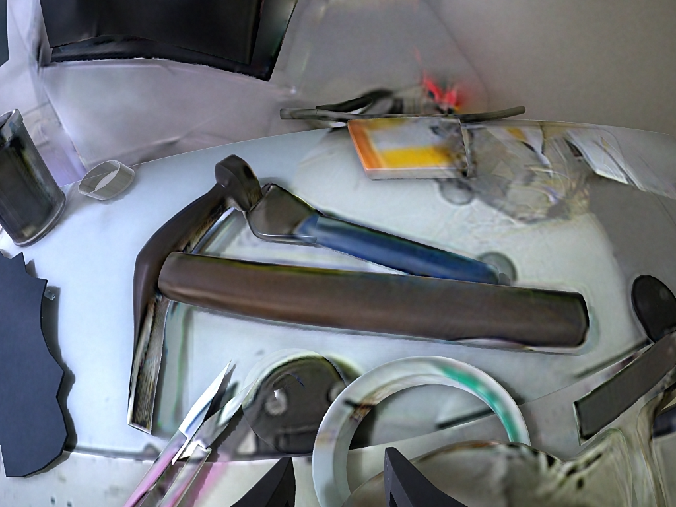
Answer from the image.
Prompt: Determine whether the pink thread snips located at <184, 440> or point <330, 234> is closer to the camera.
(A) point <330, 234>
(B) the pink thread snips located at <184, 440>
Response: (B) the pink thread snips located at <184, 440>

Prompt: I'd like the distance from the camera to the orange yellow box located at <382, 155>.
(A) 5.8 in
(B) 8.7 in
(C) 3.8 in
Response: (B) 8.7 in

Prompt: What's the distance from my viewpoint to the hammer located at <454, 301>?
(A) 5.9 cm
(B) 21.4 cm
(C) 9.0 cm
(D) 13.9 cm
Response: (D) 13.9 cm

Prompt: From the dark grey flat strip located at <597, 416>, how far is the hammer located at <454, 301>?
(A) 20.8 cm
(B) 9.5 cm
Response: (B) 9.5 cm

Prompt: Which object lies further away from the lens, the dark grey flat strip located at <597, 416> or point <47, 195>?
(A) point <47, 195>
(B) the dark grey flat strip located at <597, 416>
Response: (A) point <47, 195>

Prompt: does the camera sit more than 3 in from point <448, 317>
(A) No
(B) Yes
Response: (B) Yes

